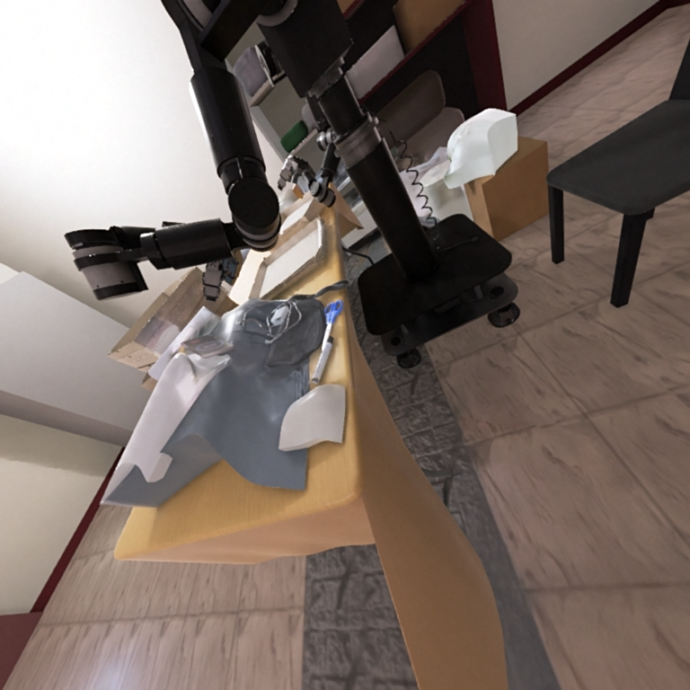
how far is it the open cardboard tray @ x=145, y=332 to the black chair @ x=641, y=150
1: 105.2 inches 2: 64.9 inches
2: 64.9 inches
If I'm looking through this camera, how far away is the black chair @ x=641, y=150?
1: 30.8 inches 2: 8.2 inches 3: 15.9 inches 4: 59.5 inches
1: 30.8 inches
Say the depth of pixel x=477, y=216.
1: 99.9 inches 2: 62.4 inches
2: 62.4 inches
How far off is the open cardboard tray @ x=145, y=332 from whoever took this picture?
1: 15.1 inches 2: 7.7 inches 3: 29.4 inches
3: 29.4 inches
